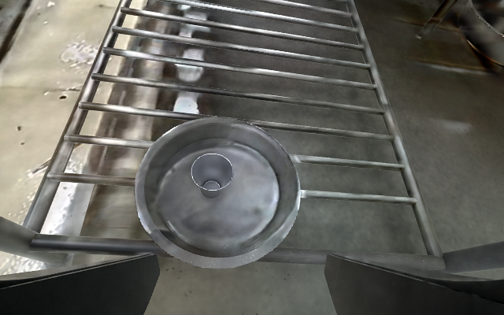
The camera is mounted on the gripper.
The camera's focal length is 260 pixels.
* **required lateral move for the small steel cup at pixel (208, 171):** Left.
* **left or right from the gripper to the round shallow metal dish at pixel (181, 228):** Left.
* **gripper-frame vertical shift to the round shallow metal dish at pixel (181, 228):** Down: 7.4 inches.
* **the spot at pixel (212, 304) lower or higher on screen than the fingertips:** Lower.
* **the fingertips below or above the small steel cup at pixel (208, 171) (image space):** Below.
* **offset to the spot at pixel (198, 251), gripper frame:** Left: 2.9 inches, then down: 7.8 inches, then forward: 7.6 inches.
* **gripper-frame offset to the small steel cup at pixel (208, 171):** Left: 2.7 inches, then down: 4.6 inches, then forward: 11.5 inches.
